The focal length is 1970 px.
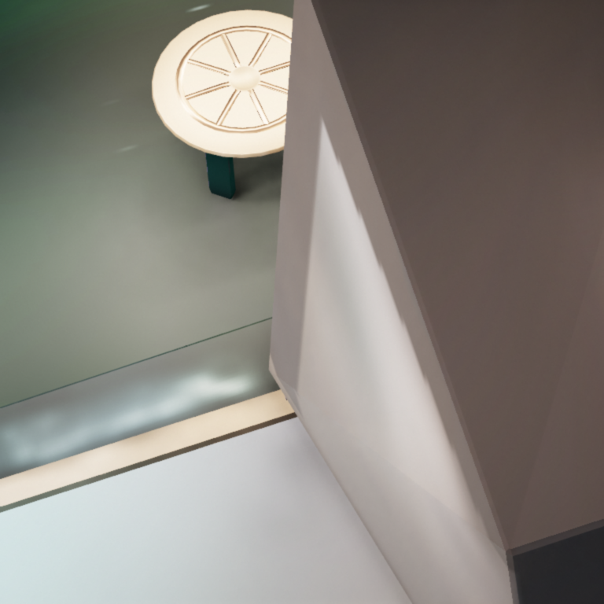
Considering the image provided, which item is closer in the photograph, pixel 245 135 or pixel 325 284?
pixel 325 284

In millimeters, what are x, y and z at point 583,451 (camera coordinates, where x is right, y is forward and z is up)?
(105, 732, -56)

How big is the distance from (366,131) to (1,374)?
389mm

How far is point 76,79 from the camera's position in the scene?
4.006 feet

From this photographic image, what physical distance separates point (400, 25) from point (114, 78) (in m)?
0.438

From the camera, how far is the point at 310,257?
36.40 inches

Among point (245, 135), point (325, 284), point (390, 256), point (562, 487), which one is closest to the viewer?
point (562, 487)

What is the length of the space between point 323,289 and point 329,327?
19mm

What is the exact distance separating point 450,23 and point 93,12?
482 millimetres

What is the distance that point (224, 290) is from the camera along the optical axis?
1132 millimetres

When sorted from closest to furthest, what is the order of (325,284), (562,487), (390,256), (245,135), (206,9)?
(562,487), (390,256), (325,284), (245,135), (206,9)

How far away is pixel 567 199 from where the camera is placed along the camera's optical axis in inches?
30.74

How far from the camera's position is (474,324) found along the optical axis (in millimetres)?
754

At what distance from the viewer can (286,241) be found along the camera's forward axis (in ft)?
3.176

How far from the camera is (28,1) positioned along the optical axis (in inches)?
49.50

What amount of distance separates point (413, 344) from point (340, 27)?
0.448 ft

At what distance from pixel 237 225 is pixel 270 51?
10.4 cm

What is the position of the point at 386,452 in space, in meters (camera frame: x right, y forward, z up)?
(0.037, 0.861, -0.066)

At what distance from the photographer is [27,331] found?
44.17 inches

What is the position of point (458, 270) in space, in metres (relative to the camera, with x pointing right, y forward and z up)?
(0.061, 0.763, 0.012)

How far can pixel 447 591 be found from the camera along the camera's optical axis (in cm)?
88.5

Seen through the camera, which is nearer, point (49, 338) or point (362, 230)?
point (362, 230)

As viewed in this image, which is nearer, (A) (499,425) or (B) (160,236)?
(A) (499,425)
